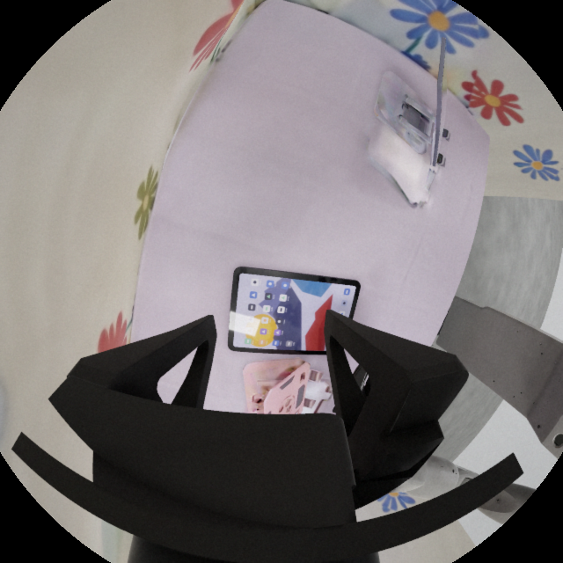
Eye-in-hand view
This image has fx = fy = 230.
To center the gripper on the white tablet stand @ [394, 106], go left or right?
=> right
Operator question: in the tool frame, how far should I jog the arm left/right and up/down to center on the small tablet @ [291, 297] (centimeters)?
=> Move the gripper 2.2 cm right and 9.6 cm down.
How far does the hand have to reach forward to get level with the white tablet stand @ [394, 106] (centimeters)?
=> 28.9 cm or so.
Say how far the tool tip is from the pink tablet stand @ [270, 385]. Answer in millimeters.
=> Approximately 302 mm.
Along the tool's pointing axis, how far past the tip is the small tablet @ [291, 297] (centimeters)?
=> Around 20.1 cm to go.
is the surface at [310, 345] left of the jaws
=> No
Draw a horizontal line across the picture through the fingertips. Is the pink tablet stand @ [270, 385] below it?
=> Yes.
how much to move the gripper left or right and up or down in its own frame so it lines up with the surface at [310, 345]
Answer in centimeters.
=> To line the gripper up with the surface at [310, 345] in its own frame, it should move 5.6 cm right and 18.3 cm down.
